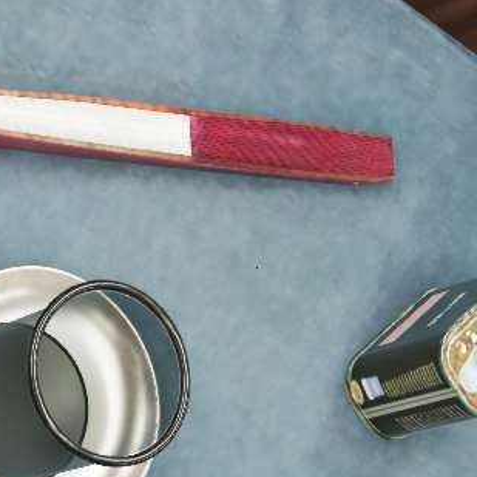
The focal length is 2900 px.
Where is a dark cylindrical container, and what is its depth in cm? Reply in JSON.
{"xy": [98, 377], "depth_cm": 149.5}
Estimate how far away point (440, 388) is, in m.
1.530
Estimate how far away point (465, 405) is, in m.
1.522
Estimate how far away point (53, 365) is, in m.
1.503
